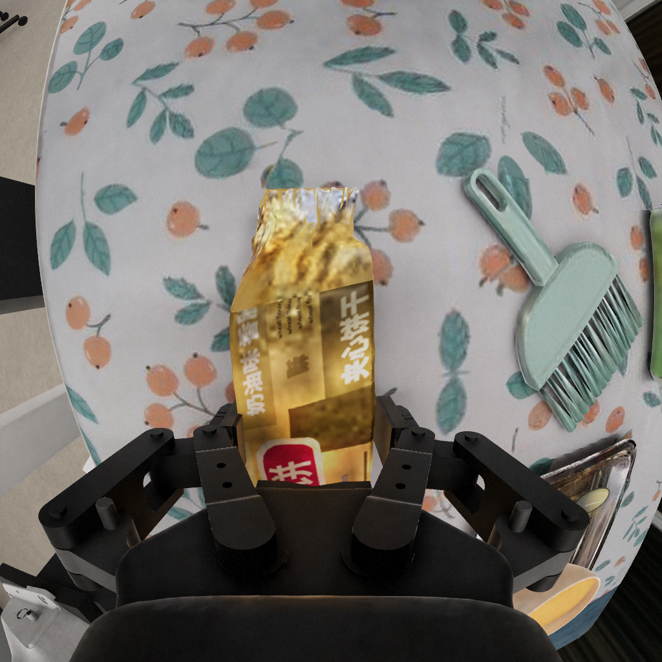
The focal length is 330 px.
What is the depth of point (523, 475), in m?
0.077
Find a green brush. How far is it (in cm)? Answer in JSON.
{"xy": [564, 286], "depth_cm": 17.2}
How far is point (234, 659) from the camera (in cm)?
1.6
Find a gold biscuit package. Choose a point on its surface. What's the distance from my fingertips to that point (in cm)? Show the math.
Where the fingertips would meet: pixel (314, 417), depth ≈ 14.9 cm
Gold biscuit package: pixel (318, 392), depth ≈ 12.1 cm
Forward = object depth - fingertip depth = 12.1 - 14.9 = -2.8 cm
Right of the fingertips ≈ 0.3 cm
Down from the fingertips ≈ -1.7 cm
Straight-line distance = √(forward² + right² + down²) = √((-2.8)² + 0.3² + (-1.7)²) = 3.3 cm
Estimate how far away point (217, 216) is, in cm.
16.9
